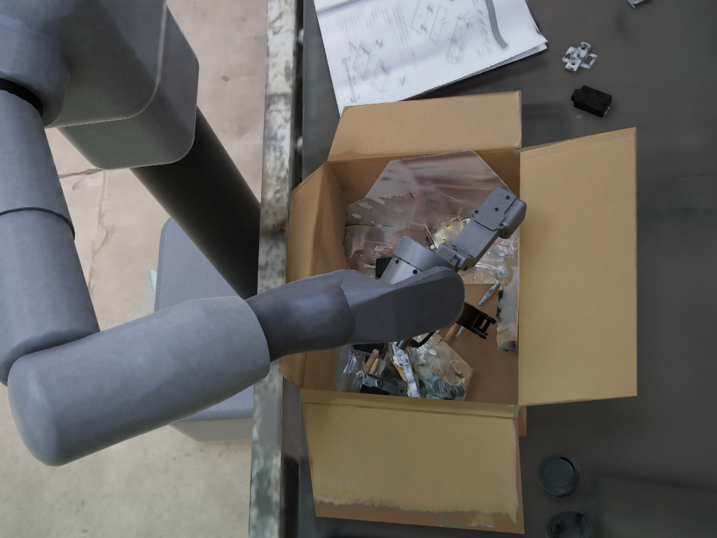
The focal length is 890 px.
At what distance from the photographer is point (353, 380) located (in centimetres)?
106.2

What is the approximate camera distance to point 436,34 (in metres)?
1.27

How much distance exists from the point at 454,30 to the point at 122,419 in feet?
2.70

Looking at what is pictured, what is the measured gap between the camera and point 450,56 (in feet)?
4.11

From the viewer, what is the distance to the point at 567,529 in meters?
0.94

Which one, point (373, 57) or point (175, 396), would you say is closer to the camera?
point (175, 396)

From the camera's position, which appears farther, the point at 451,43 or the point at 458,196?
the point at 451,43

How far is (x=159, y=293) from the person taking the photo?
1879 millimetres

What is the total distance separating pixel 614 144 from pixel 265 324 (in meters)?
0.47

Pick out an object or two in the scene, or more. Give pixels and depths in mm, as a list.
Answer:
- brown cardboard box (589, 188): 966 mm
- dark round cylinder (559, 473): 970 mm
- metal bracket (582, 55): 1209 mm
- black rectangular block (593, 103): 1165 mm

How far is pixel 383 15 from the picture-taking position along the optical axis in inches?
51.44

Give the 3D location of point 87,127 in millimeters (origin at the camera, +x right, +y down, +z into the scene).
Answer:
(-324, -169, 1058)

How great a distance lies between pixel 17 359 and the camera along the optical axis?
66.3 cm

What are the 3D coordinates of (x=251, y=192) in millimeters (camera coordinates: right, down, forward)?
(-174, -125, 1442)

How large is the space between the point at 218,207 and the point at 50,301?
0.67m

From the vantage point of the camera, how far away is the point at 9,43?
81.3cm

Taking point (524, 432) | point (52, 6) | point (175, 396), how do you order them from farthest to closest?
point (524, 432), point (52, 6), point (175, 396)

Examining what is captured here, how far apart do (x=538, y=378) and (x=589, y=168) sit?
243 millimetres
